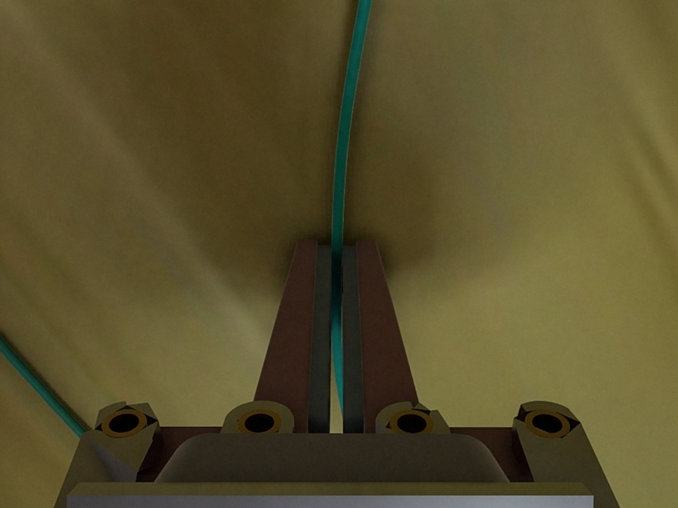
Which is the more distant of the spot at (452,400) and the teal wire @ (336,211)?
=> spot at (452,400)
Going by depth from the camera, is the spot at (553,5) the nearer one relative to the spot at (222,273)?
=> yep
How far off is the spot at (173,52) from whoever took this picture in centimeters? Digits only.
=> 15.9
